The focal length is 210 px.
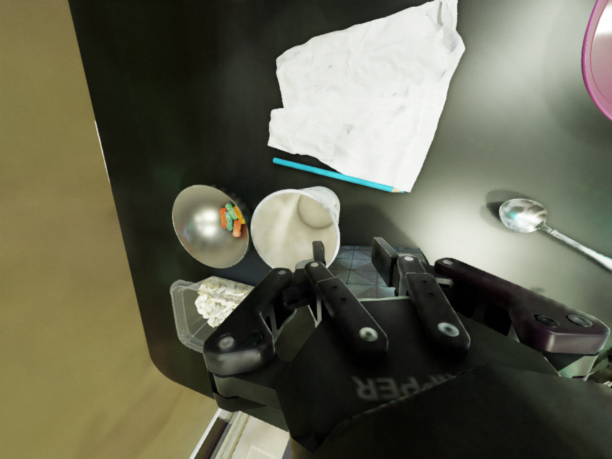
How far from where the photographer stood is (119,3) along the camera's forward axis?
28.3 cm

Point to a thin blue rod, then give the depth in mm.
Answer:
[349,179], 271 mm

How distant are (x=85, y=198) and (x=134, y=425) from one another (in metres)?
0.65

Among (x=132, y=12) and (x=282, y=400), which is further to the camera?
(x=132, y=12)

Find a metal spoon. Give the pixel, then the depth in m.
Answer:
(516, 209), 0.235 m

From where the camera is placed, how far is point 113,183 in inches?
15.68

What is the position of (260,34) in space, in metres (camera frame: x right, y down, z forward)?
(-0.054, -0.230, 0.250)

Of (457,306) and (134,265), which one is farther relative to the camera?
(134,265)

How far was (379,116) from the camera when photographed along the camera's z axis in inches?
9.60

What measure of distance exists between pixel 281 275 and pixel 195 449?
138.3 centimetres

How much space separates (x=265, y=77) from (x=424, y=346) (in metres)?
0.31

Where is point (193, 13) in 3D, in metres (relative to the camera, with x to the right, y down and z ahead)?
(-0.138, -0.267, 0.262)

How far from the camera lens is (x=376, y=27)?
0.716 feet

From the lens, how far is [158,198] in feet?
1.25

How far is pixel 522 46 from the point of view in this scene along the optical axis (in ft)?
0.64

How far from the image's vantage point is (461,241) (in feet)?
0.88

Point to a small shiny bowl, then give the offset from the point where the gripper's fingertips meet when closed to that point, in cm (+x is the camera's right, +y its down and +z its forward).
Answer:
(190, 207), offset (-20.8, -5.0, 15.6)

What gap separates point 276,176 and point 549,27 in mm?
301

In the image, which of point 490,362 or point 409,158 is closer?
point 490,362

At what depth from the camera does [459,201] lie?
0.25 m

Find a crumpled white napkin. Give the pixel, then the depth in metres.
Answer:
(378, 97), 0.236 metres
